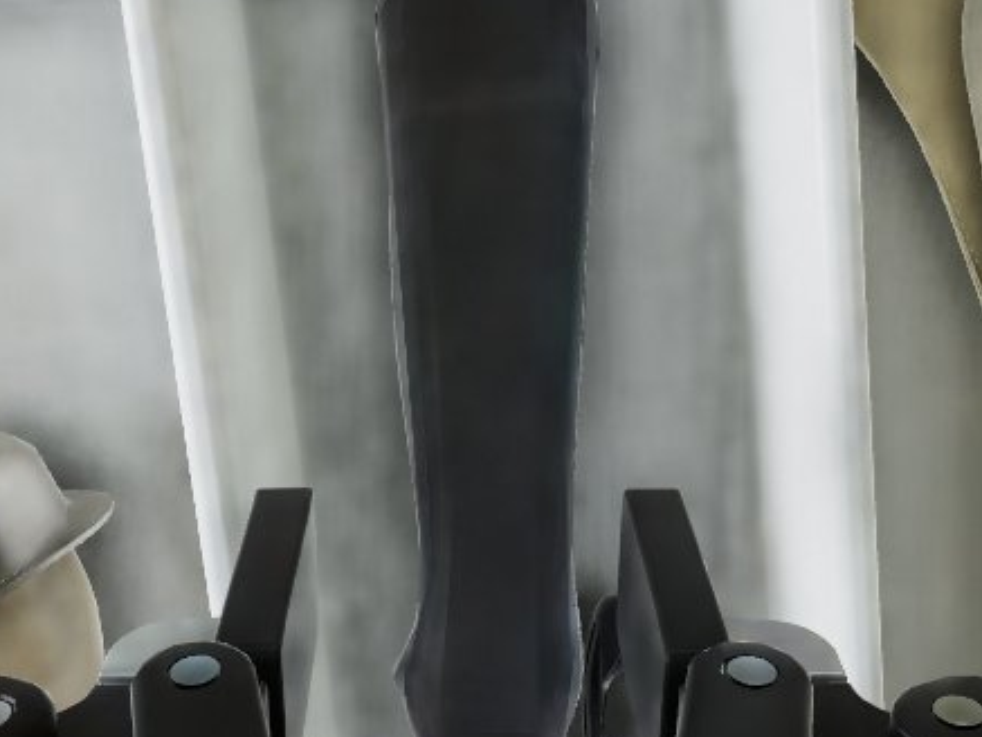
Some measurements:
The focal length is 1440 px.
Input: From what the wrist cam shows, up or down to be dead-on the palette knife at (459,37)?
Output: up
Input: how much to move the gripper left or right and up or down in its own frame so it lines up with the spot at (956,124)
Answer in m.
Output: 0.076 to the right and 0.044 up
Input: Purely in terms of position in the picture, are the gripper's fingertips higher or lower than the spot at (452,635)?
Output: higher
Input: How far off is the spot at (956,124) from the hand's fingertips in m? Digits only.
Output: 0.103
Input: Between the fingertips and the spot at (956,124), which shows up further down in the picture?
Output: the fingertips
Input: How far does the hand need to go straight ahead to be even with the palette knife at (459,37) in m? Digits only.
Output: 0.055
